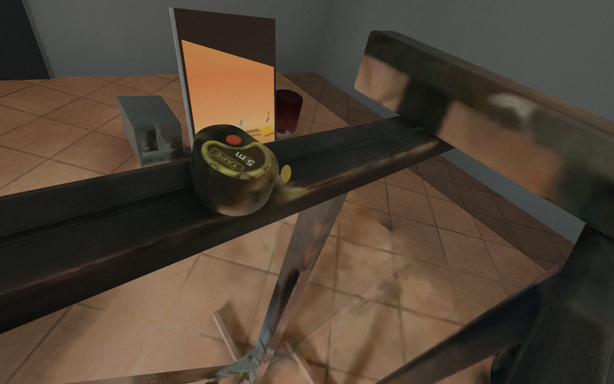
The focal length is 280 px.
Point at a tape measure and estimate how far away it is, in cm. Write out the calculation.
Position in the image: (252, 167)
Opposite edges: (191, 155), (273, 186)
Apparent size = sqrt((273 - 191)^2 + (186 - 155)^2) = 88 px
Real size ≈ 6.1 cm
Distance = focal length * real size / apparent size = 280 * 6.1 / 88 = 19.4 cm
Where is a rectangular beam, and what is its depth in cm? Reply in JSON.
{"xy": [480, 118], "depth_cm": 31.7}
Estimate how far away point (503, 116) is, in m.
0.301
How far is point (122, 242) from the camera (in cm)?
15.8
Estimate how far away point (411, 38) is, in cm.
38.8
